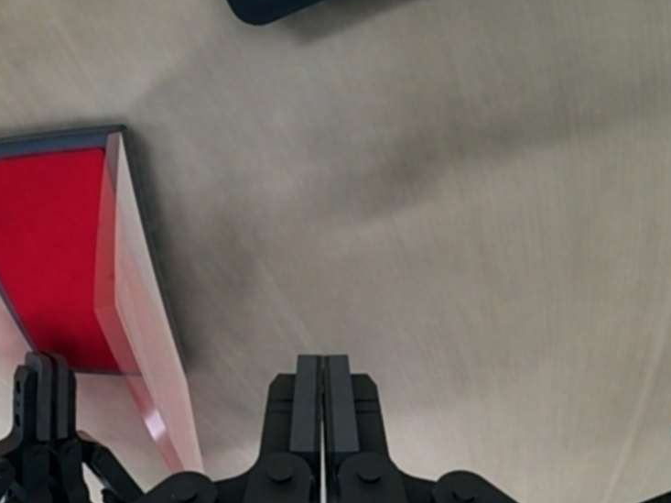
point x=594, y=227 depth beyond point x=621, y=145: 2.3 centimeters
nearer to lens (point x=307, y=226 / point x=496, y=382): point x=307, y=226
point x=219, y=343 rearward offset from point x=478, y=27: 8.0 centimeters
